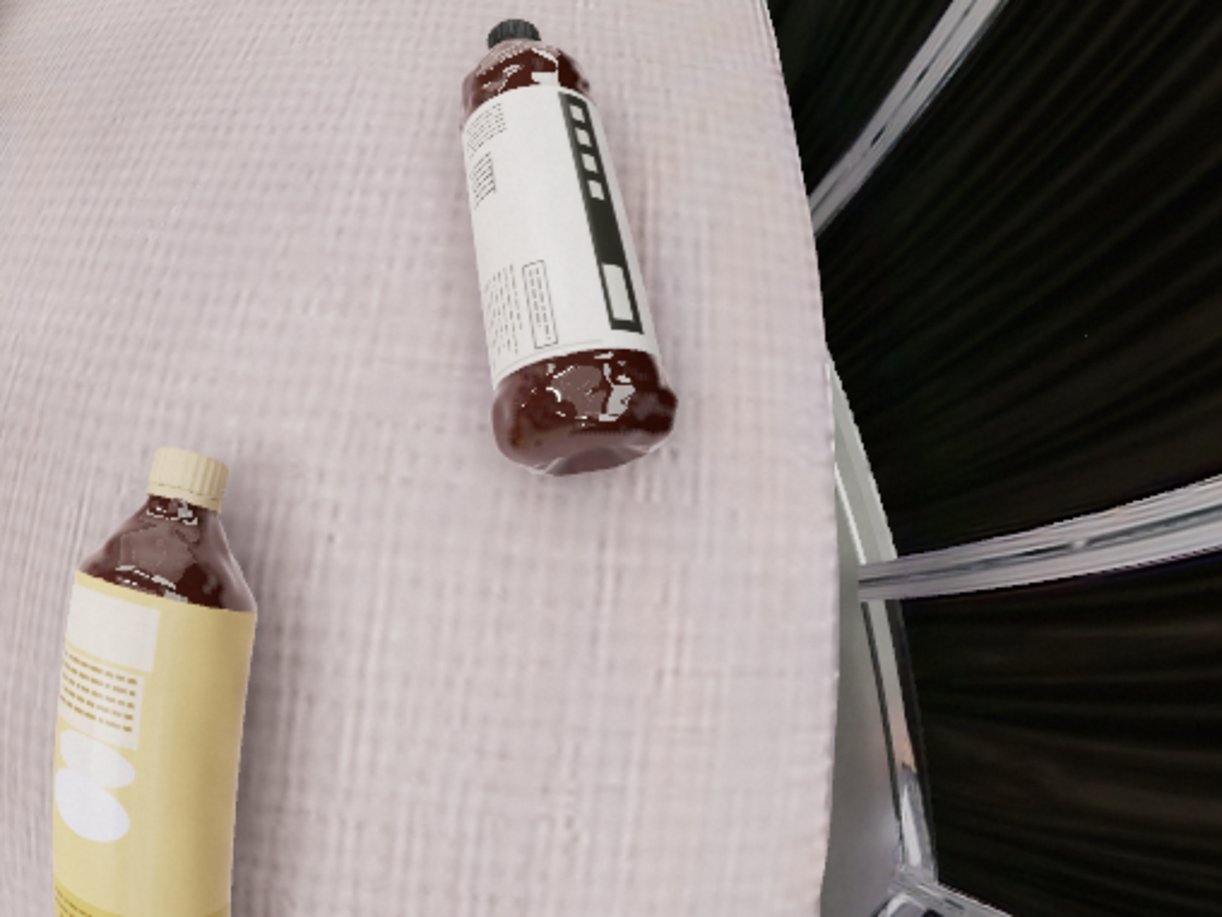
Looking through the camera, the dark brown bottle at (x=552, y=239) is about 204 mm away.
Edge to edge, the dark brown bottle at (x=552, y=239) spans 54 mm.
